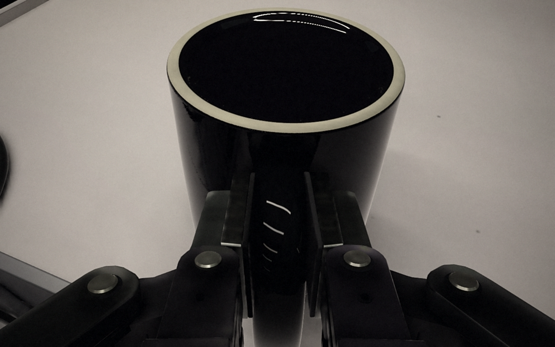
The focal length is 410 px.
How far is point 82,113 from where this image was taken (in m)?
0.275

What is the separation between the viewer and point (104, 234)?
0.210 m

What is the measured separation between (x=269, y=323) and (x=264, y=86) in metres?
0.073

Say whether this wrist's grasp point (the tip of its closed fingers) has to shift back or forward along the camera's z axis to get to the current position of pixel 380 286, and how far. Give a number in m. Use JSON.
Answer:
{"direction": "back", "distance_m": 0.051}

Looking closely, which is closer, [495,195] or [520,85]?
[495,195]

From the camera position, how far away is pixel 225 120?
0.116 m

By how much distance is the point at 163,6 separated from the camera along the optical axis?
385 millimetres

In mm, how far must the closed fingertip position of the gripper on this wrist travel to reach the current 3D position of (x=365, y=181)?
37

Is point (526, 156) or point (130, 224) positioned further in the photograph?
point (526, 156)

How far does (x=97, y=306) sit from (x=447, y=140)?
0.811ft

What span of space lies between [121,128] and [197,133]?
0.526ft

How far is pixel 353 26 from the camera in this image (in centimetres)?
16.0

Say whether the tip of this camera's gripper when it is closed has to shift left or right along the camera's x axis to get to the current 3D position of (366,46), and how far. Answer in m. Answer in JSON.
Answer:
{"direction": "right", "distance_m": 0.033}

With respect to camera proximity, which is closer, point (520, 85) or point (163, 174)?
point (163, 174)

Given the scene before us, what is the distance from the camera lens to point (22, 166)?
0.792ft

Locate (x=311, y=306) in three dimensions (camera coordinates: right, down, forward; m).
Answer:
(0.008, 0.031, 0.094)

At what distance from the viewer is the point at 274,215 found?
0.105 m

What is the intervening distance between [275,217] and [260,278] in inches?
0.62

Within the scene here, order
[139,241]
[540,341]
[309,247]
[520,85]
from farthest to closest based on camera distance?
[520,85] > [139,241] > [309,247] > [540,341]

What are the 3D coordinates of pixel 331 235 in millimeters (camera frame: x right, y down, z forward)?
(12, 14, 88)

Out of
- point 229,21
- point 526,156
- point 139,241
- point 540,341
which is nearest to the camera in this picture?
point 540,341

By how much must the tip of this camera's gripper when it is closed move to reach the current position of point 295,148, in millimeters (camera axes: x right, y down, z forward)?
(5, -15, -6)

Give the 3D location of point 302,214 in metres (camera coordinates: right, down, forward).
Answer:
(0.007, 0.011, 0.107)

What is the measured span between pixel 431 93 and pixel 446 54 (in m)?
0.062

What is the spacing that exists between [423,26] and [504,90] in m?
0.104

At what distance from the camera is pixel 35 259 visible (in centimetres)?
19.9

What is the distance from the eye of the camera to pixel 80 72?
309 millimetres
